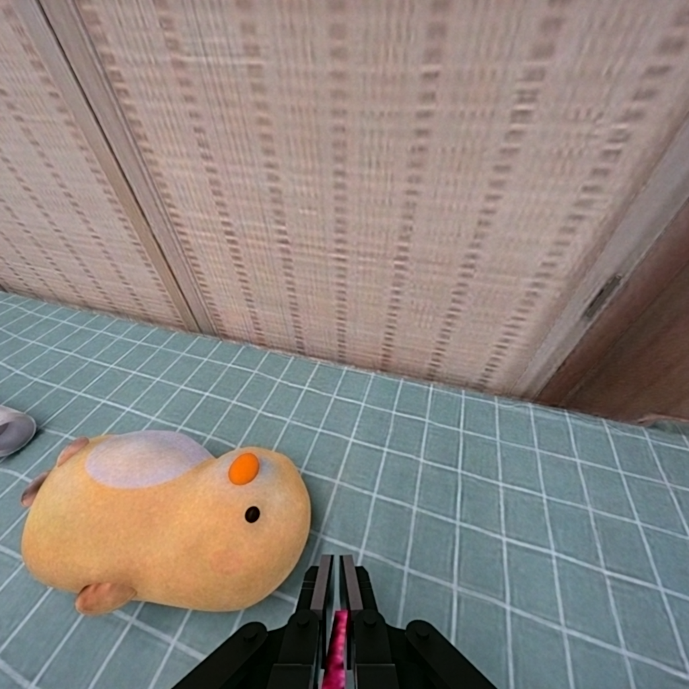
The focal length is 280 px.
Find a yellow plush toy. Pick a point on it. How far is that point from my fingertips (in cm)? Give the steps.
Where the fingertips would meet: at (337, 582), depth ≈ 14.3 cm
Yellow plush toy: at (182, 556), depth ≈ 17.5 cm
Forward = object depth - fingertip depth = 17.5 - 14.3 = 3.2 cm
Right of the fingertips ≈ -9.7 cm
Down from the fingertips ≈ 1.1 cm
Total distance = √(forward² + right² + down²) = √(3.2² + (-9.7)² + 1.1²) = 10.3 cm
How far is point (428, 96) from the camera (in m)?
0.198
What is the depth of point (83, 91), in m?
0.247
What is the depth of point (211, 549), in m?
0.176
